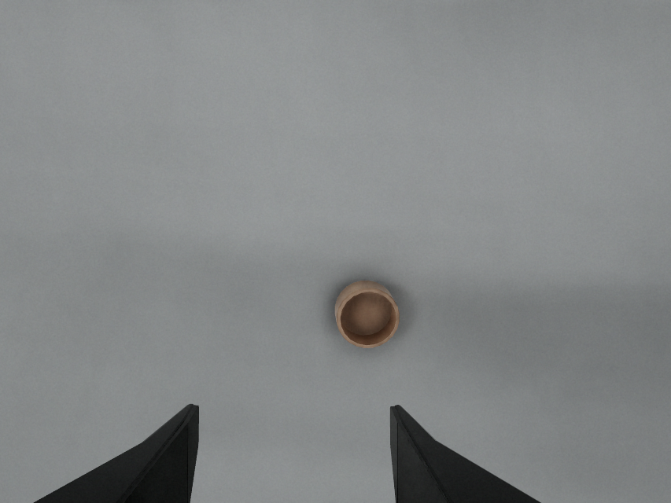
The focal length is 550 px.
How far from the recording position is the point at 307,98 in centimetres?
27.1

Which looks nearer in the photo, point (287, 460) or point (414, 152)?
point (414, 152)

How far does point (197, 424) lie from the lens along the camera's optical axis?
0.15 m

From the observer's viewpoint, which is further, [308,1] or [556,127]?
[556,127]

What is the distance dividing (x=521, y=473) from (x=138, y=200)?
0.26 m

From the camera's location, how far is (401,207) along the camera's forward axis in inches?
11.22

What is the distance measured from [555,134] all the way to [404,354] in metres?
0.14

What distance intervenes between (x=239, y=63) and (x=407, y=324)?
159 millimetres

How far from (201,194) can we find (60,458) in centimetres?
17.1

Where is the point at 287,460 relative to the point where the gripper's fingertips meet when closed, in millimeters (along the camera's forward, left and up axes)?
(159, 16, -62)

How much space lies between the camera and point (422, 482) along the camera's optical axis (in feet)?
0.38

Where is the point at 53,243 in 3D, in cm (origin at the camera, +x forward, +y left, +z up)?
(27.7, 14.5, 0.4)

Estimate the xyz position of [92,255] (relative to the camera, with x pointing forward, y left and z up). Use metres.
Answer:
(0.280, 0.125, -0.002)

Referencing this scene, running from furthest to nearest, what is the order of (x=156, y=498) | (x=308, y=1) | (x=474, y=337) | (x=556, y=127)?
(x=474, y=337) → (x=556, y=127) → (x=308, y=1) → (x=156, y=498)

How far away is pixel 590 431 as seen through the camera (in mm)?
319

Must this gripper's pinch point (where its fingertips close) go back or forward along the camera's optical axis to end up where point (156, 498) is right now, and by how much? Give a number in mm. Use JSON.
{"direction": "back", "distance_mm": 39}

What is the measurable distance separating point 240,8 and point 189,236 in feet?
0.37

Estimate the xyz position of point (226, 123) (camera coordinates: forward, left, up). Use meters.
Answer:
(0.271, 0.054, 0.063)

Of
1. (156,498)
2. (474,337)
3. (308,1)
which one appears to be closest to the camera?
(156,498)

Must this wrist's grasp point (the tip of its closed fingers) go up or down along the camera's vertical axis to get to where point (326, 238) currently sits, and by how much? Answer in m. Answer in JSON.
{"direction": "up", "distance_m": 0.063}

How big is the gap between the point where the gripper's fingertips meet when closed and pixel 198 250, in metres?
0.15

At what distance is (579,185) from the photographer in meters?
0.29

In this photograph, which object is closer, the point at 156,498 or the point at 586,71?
the point at 156,498

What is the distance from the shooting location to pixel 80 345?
29.0cm

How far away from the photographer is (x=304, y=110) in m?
0.27

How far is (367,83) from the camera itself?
27.1cm

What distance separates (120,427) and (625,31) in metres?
0.33
